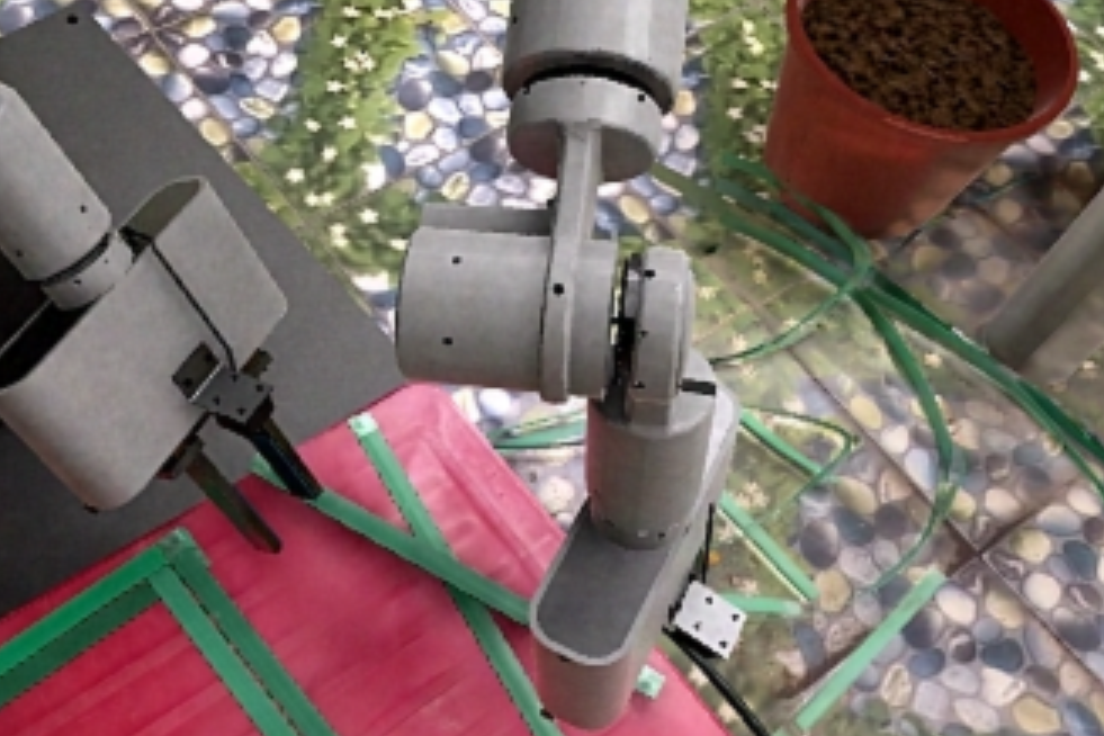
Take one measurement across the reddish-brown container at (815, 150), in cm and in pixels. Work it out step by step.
Physical size ≈ 30.1 cm
Edge pixels: (779, 68), (1063, 109)
Size in the image = √((1063 - 779)² + (109 - 68)²) = 287 px
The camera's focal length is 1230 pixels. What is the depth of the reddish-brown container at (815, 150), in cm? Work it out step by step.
Depth = focal length · physical size / size in the image = 1230 · 30.1 / 287 = 129.0 cm
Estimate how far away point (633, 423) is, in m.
0.477
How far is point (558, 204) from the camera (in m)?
0.451
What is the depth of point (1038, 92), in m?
1.397
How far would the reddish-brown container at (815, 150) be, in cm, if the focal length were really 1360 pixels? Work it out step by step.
Depth = focal length · physical size / size in the image = 1360 · 30.1 / 287 = 142.6 cm
